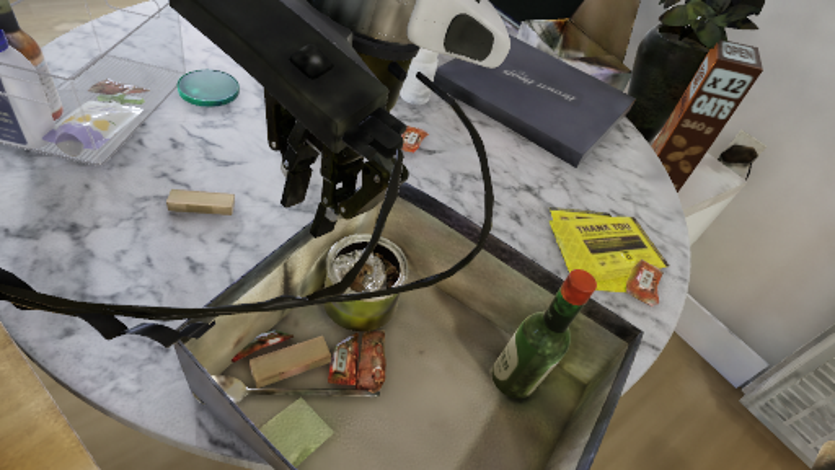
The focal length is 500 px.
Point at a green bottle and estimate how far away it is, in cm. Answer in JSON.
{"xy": [511, 376], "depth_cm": 49.3}
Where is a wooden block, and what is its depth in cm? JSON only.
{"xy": [305, 353], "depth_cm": 49.1}
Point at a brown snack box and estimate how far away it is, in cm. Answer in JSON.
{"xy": [710, 110], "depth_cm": 91.4}
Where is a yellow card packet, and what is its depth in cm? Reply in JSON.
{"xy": [589, 245], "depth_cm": 69.8}
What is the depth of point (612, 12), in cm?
114.6
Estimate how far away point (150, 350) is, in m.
0.483
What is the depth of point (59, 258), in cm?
53.2
